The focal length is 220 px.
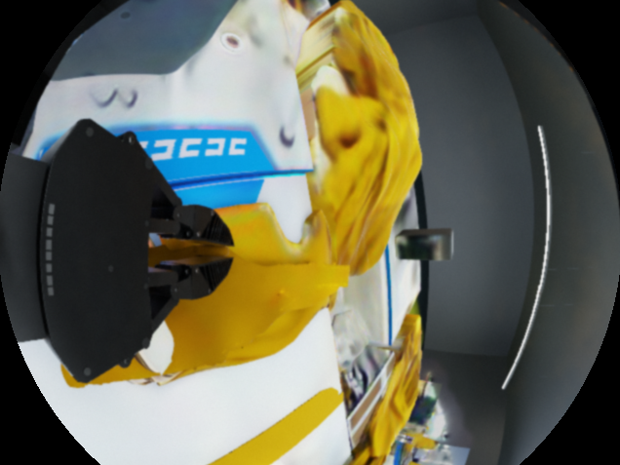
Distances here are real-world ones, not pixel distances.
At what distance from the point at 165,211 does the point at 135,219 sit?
4.2 centimetres

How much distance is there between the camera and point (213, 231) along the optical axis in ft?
0.474

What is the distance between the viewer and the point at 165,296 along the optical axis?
0.098 metres

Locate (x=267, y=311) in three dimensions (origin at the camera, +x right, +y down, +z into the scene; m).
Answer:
(-0.050, 0.093, 0.239)

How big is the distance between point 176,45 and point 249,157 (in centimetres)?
16.4

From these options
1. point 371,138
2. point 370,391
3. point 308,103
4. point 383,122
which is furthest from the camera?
point 370,391

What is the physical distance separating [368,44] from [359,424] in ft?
4.361

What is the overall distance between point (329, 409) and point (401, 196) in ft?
2.004

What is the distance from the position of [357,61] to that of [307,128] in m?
0.302

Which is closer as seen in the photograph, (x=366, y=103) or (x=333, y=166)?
(x=333, y=166)

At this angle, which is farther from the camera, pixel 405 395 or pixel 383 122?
pixel 405 395

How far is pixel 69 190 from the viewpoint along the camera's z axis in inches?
1.25

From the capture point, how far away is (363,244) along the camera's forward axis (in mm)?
575

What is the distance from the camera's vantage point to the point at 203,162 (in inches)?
8.19

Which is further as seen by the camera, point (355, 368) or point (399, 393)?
point (399, 393)

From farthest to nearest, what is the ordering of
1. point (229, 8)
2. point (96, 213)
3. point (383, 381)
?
point (383, 381) > point (229, 8) > point (96, 213)

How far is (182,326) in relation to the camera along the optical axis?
0.151 meters

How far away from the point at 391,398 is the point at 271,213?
99.9 centimetres

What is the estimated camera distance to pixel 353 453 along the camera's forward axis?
513 millimetres

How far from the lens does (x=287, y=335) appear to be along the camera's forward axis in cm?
28.1

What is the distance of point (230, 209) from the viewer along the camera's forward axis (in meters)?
0.237

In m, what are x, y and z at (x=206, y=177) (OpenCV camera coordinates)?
(-0.114, -0.060, 0.212)

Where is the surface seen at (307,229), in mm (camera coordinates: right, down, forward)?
(-4, -5, 334)
